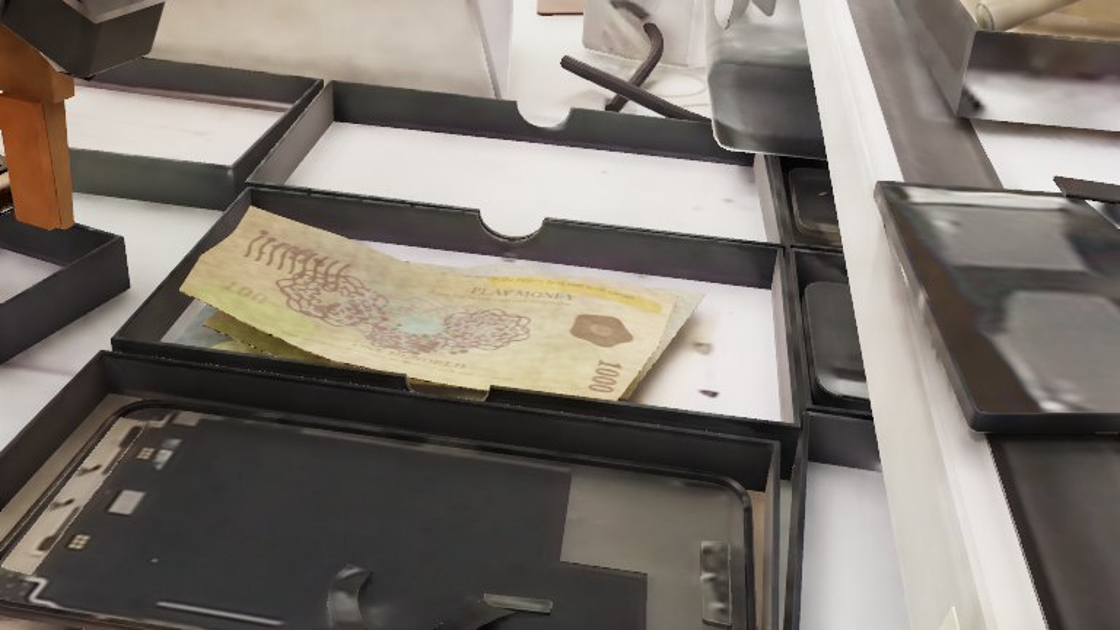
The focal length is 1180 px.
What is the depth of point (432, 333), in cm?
32.7
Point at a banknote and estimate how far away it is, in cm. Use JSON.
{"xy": [479, 328], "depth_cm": 32.9}
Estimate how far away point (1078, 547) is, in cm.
11.5
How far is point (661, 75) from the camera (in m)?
0.574
